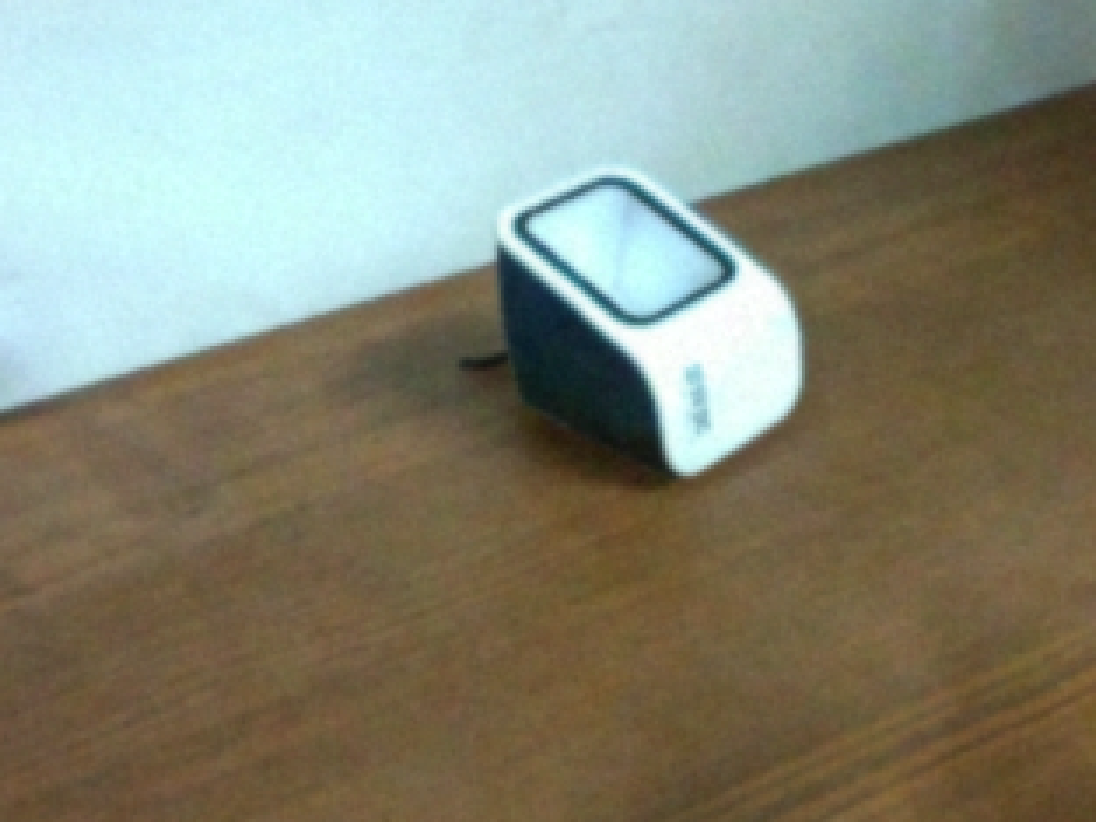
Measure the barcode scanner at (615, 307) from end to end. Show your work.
Real span ~ 14.5 cm
Edge pixels: (497, 243), (794, 405)
Apparent span = sqrt((794 - 497)**2 + (405 - 243)**2) = 338 px
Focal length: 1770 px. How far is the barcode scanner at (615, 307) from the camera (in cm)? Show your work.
Depth = focal length * real span / apparent span = 1770 * 14.5 / 338 = 75.9 cm
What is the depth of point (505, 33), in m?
0.871
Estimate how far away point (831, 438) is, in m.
0.754
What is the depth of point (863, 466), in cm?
73.4
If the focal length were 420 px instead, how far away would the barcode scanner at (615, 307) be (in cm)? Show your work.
Depth = focal length * real span / apparent span = 420 * 14.5 / 338 = 18.0 cm
